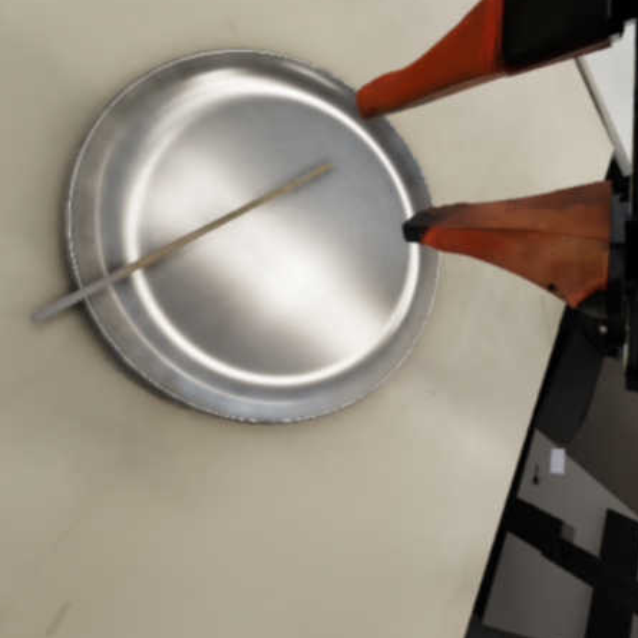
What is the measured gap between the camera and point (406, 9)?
0.277 m

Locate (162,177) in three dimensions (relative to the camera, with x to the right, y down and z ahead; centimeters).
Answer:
(-8.7, -9.2, 21.7)

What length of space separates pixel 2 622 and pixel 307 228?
0.246m

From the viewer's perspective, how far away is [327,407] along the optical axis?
259 mm

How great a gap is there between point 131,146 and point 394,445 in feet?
0.945

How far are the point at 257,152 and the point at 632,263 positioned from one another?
0.762ft

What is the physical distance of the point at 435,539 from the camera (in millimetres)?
329

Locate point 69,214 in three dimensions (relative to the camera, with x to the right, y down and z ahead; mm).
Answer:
(-115, -58, 191)

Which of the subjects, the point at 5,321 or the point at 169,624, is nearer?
the point at 5,321

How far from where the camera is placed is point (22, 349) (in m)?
0.206

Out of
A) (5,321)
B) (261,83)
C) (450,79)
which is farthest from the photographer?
(261,83)

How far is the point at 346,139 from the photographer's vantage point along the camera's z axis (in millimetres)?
262

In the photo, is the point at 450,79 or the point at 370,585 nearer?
the point at 450,79

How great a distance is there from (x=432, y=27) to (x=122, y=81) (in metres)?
0.302

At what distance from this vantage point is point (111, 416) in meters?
0.223

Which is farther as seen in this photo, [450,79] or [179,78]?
[179,78]

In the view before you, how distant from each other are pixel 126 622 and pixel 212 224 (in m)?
0.219

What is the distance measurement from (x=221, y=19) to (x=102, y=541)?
32.2 centimetres

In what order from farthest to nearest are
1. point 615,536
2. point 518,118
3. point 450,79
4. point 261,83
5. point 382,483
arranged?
1. point 615,536
2. point 518,118
3. point 382,483
4. point 261,83
5. point 450,79

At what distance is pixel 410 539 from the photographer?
1.040 feet

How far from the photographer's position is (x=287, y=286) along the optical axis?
253 millimetres

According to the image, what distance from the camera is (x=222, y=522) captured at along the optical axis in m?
0.252

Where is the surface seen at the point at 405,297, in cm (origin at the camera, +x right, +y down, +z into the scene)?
(8.6, -2.6, 29.6)
